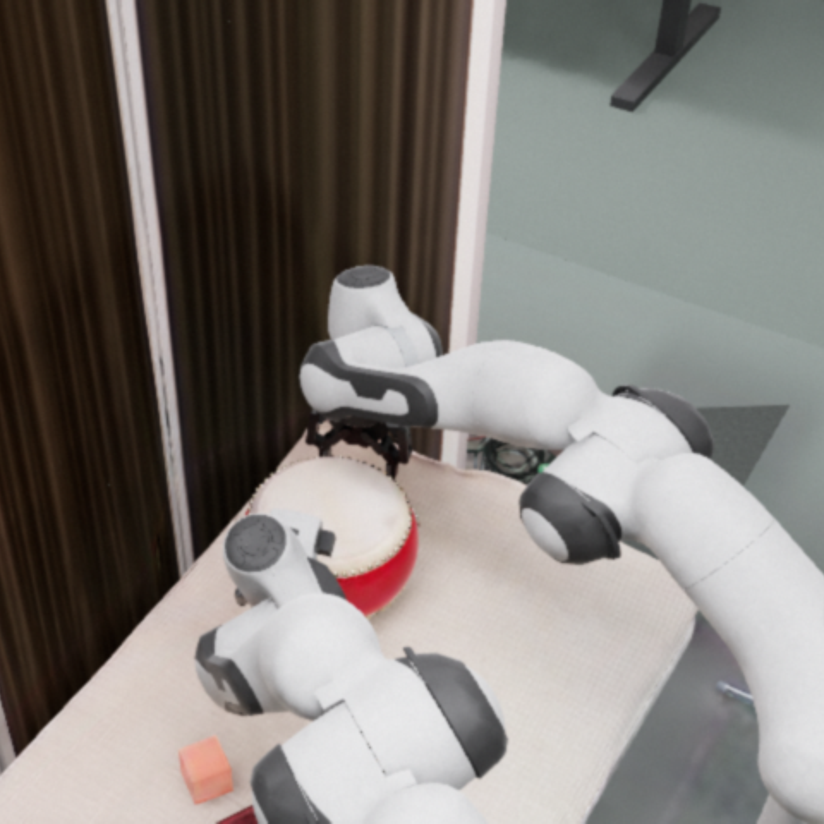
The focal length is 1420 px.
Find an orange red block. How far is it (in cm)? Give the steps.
Location: (196, 768)
Opposite edges: (195, 743), (216, 796)
Size in the image = sqrt((216 - 195)^2 + (796 - 743)^2) = 57 px
True size: about 6.8 cm
Depth = focal length * true size / size in the image = 1420 * 6.8 / 57 = 169.4 cm
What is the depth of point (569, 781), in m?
1.697
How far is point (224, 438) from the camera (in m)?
2.338
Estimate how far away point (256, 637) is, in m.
1.332
